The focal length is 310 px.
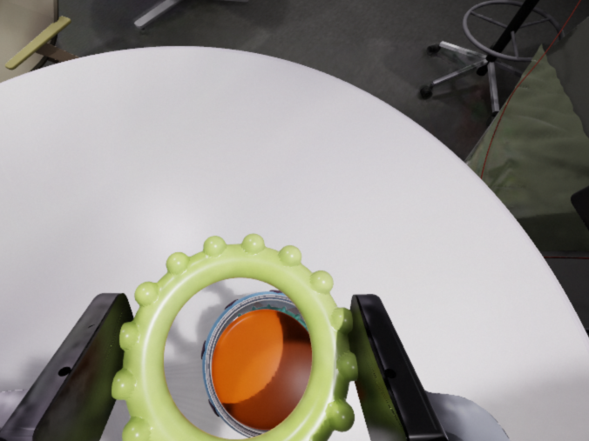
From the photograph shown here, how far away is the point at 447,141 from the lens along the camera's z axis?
1.766m

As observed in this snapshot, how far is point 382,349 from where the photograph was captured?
0.069 m

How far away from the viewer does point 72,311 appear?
28.9 centimetres

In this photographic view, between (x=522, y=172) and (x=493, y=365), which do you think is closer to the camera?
(x=493, y=365)

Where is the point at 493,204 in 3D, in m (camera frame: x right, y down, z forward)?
(0.219, -0.018, 0.369)

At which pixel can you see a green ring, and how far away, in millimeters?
[326,327], 86 millimeters

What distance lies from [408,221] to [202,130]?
0.275m

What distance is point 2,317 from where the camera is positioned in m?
0.281

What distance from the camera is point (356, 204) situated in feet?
1.177

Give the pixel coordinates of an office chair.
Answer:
(491, 53)

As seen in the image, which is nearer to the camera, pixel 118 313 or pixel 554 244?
pixel 118 313

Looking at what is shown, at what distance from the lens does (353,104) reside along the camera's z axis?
419 millimetres

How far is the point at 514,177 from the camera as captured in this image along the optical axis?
1107mm

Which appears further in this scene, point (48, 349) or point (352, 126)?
point (352, 126)

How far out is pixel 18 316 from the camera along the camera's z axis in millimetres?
283

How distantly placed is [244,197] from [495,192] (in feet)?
3.328

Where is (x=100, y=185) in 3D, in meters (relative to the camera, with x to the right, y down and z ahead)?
(-0.237, -0.043, 0.347)

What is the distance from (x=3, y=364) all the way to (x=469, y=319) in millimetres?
449

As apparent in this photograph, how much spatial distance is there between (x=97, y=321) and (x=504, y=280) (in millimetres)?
370
